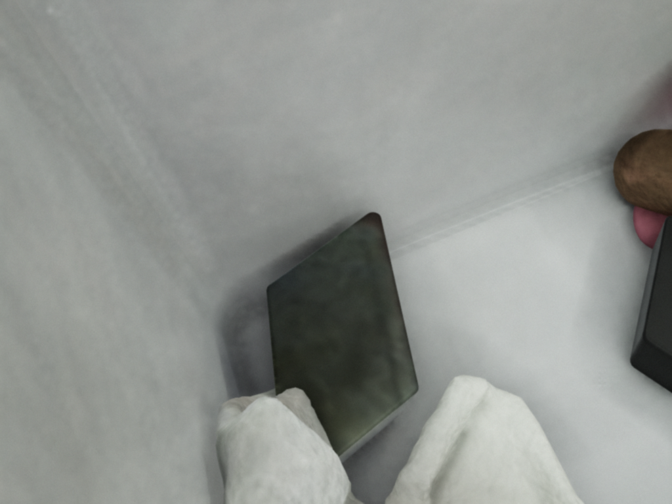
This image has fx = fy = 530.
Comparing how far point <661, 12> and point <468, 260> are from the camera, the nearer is point <661, 12>.
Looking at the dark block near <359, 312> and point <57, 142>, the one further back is the dark block near <359, 312>.
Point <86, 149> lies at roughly 0.097 meters from the camera.
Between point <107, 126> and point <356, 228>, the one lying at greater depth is point <356, 228>.
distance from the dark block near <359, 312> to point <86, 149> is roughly 0.075 meters
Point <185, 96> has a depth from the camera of 0.108 meters.
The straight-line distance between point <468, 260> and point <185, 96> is 0.120 meters.
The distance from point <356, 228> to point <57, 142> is 0.084 meters.
